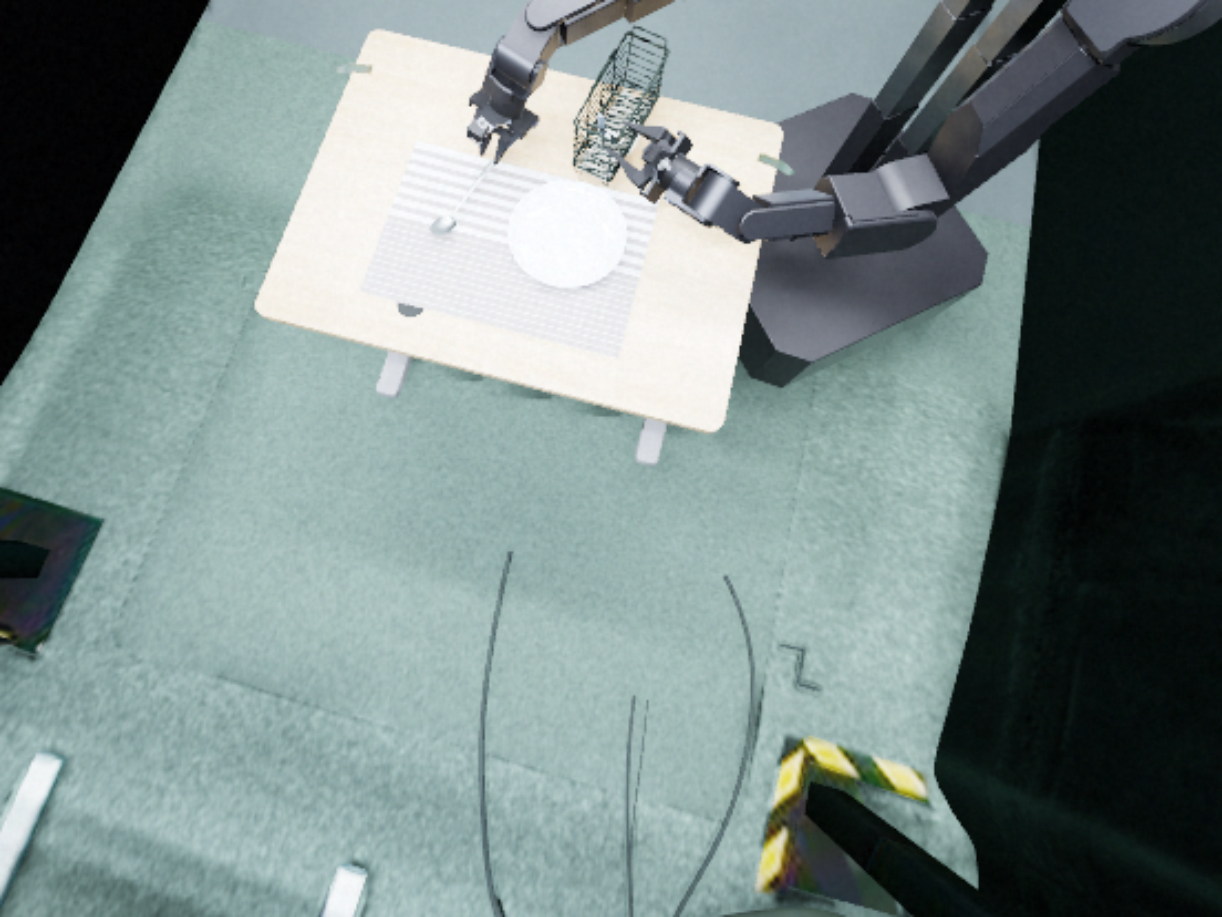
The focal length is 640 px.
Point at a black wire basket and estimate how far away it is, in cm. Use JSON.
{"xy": [589, 162], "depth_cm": 113.5}
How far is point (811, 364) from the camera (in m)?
1.509
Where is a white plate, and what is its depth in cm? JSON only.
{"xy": [565, 233], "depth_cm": 110.2}
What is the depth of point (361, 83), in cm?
117.6
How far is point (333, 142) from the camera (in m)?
1.143
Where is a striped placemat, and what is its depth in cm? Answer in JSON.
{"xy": [457, 275], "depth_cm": 108.1}
